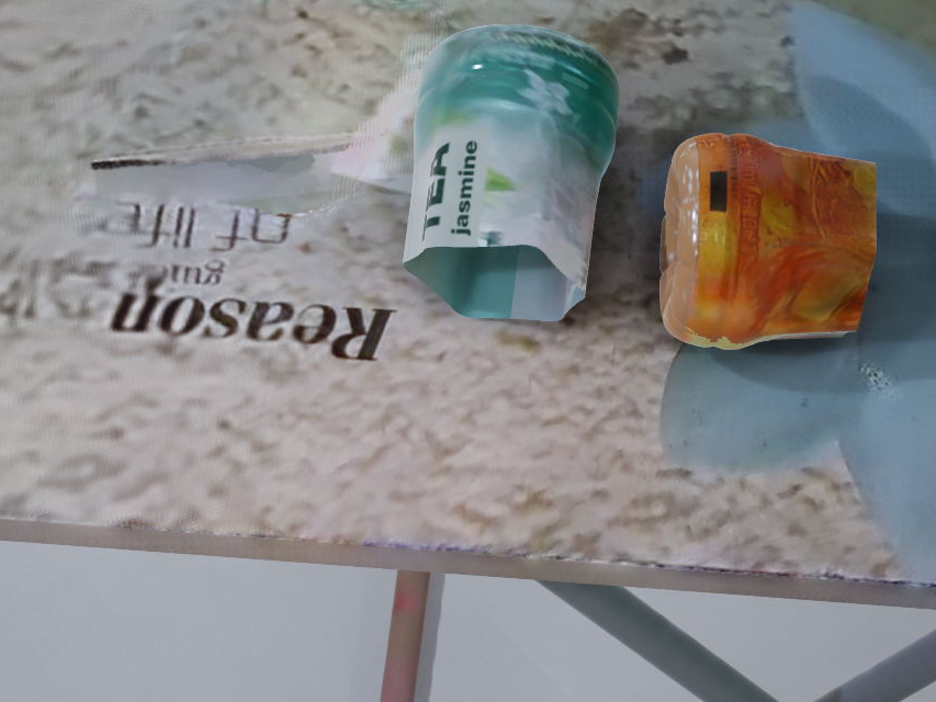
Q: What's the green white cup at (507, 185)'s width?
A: about 6 centimeters
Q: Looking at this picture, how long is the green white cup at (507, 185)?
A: about 10 centimeters
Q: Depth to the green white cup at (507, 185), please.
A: about 124 centimeters
